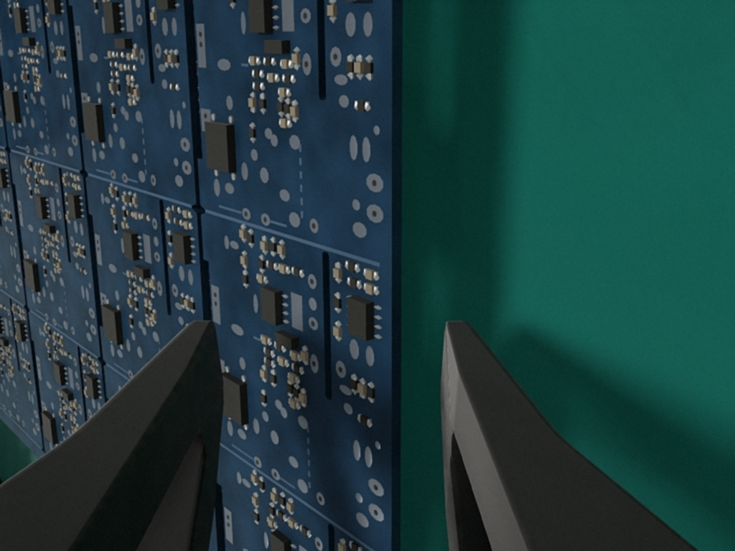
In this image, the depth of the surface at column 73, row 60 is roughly 17.6 centimeters.
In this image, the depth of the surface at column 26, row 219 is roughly 21.7 centimeters.
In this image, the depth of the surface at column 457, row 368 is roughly 9.9 centimeters.
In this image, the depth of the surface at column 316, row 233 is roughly 11.9 centimeters.
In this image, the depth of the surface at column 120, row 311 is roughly 18.0 centimeters.
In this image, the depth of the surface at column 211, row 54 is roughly 13.3 centimeters.
